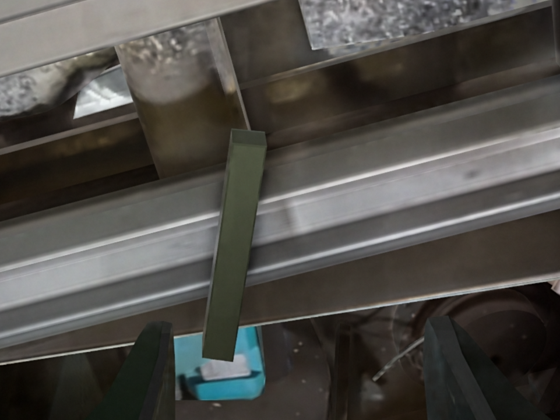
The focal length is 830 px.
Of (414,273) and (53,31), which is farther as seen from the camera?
(414,273)

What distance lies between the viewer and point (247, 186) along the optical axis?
278 millimetres

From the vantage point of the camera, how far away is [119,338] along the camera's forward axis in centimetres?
46.4

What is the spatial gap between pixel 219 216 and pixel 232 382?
102.4 cm

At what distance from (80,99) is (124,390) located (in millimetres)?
364

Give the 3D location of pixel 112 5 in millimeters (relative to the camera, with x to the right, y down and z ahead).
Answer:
(-55, -67, 267)

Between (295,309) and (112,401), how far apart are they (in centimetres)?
34.1

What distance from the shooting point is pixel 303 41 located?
0.478 m

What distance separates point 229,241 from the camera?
0.941ft

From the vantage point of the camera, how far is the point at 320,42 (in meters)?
0.463

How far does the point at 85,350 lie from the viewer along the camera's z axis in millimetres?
459

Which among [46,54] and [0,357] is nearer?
[46,54]

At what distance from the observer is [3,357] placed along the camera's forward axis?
46.1 cm

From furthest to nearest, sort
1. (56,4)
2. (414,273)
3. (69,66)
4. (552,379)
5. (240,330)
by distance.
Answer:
(552,379) > (240,330) > (414,273) > (69,66) > (56,4)

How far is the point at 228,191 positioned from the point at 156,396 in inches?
5.96

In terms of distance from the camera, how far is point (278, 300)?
0.479m

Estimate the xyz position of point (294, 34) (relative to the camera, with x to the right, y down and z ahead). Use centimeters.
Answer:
(0.8, -10.1, 47.5)
